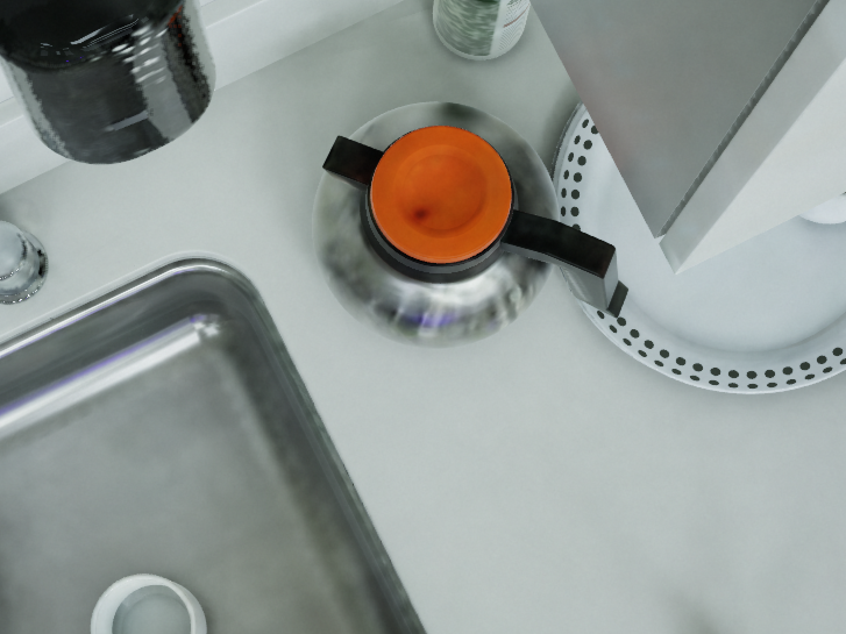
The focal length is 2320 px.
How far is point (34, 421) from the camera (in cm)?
178.3
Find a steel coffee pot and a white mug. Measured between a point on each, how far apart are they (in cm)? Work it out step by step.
Steel coffee pot: at (499, 291), depth ≈ 152.1 cm
White mug: at (148, 618), depth ≈ 174.9 cm
Difference across the image ≈ 34.4 cm
Depth difference = 174.9 − 152.1 = 22.8 cm
Distance = √(difference across the image² + depth difference²) = √(34.4² + 22.8²) = 41.3 cm
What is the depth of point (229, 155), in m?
1.670
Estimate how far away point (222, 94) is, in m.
1.678
